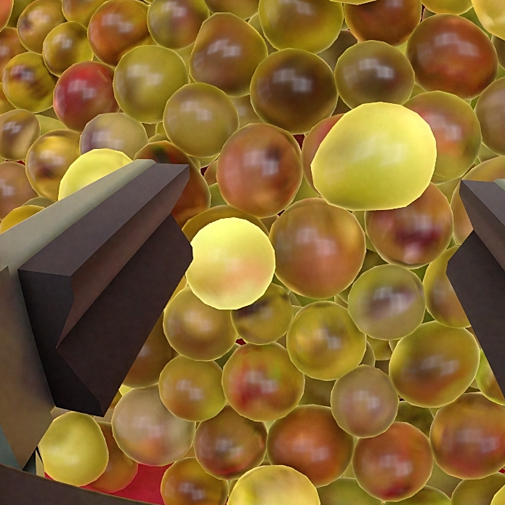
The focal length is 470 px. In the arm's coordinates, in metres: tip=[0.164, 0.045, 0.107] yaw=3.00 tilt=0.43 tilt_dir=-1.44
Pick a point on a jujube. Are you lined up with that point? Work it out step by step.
Jujube: at (399, 162)
Spot straight below the gripper: (344, 227)
Offset right in the image ≈ 0.018 m
Offset up in the image ≈ 0.019 m
Image right, in the arm's axes = (cos(yaw), sin(yaw)) = (cos(3.00), sin(3.00)) = (-0.990, 0.141)
Image up, in the arm's axes = (-sin(yaw), cos(yaw)) = (-0.141, -0.990)
Move = offset right × image right + offset up × image up = 0.018 × (-0.990, 0.141) + 0.019 × (-0.141, -0.990) = (-0.020, -0.016) m
New position = tip + move = (0.164, 0.045) + (-0.020, -0.016) = (0.144, 0.029) m
Length of the move = √((-0.020)² + (-0.016)²) = 0.026 m
Lined up (within 0.02 m)? 0.026 ≥ 0.02, so no
